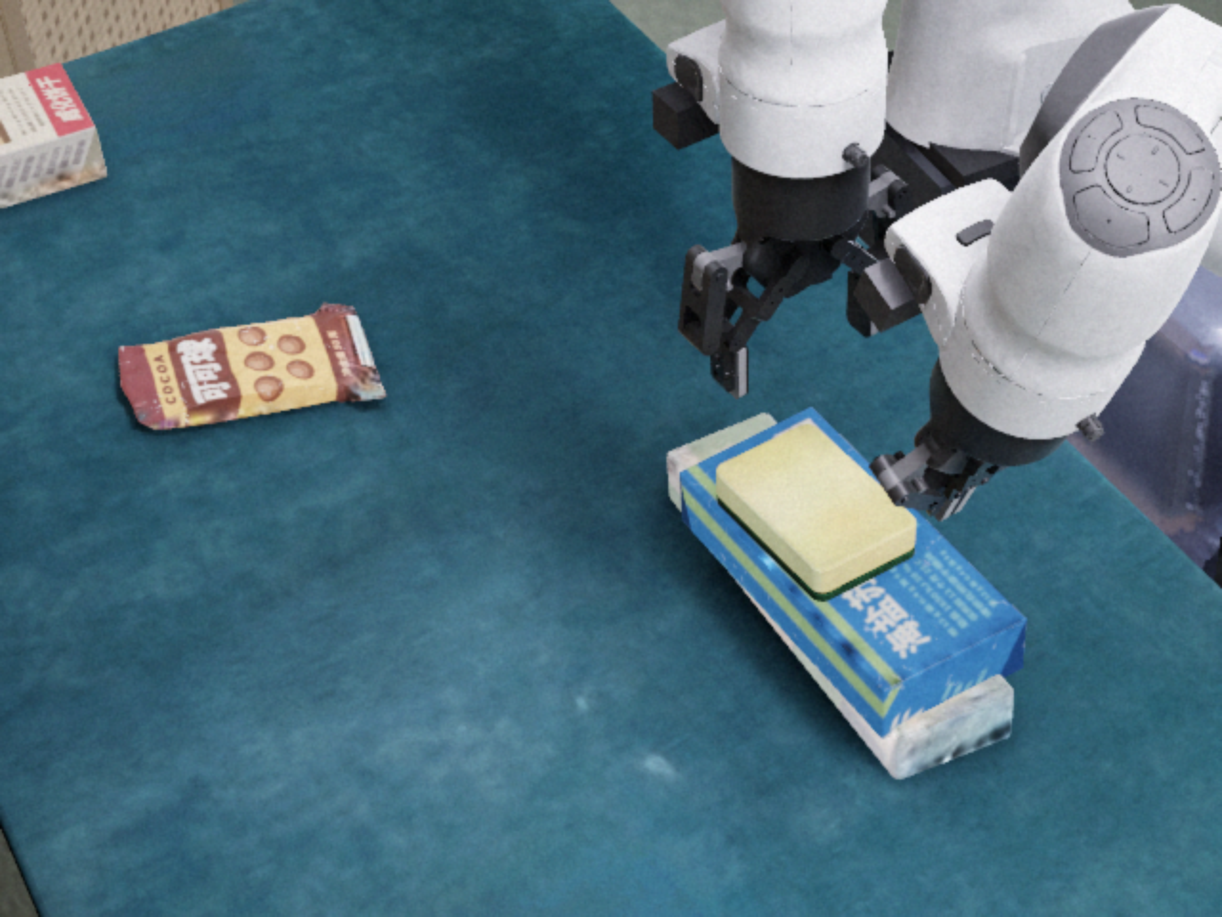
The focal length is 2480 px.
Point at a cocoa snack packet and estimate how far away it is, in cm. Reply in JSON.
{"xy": [277, 354], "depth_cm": 170.8}
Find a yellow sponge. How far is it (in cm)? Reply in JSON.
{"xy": [835, 541], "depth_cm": 142.6}
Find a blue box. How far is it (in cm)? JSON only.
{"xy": [953, 633], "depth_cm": 140.5}
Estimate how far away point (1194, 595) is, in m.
1.517
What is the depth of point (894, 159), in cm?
189.8
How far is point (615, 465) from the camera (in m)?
1.635
